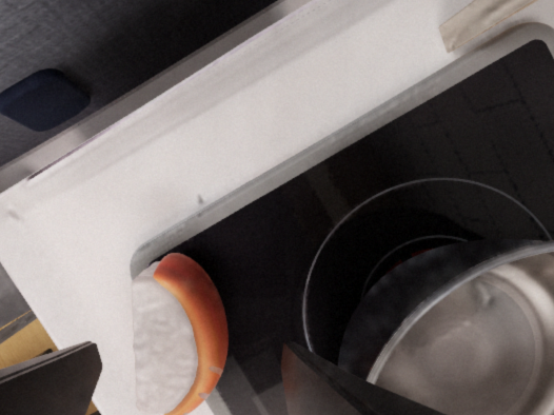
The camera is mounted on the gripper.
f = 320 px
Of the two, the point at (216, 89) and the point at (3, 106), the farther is the point at (3, 106).
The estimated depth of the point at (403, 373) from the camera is 14.5 cm.
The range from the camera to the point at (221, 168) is 13.2 cm.
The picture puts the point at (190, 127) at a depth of 12.9 cm.
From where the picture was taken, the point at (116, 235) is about 12.8 cm away.
